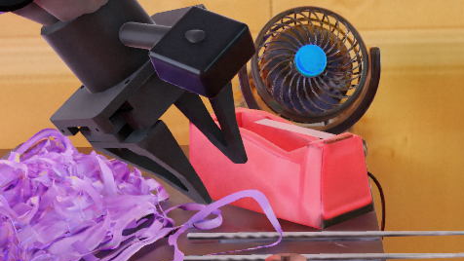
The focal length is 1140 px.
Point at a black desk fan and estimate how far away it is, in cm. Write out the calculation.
Pixel: (289, 72)
Opposite edges: (255, 38), (374, 97)
Size in the image = √((374 − 255)² + (97 − 38)²) = 133 px
Real size ≈ 12.1 cm
Distance from the camera = focal length × real size / size in the image = 1140 × 12.1 / 133 = 103.7 cm
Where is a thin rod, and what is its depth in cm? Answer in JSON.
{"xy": [340, 259], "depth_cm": 80.6}
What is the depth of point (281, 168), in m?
0.893
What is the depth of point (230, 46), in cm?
60.0
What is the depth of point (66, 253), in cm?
80.3
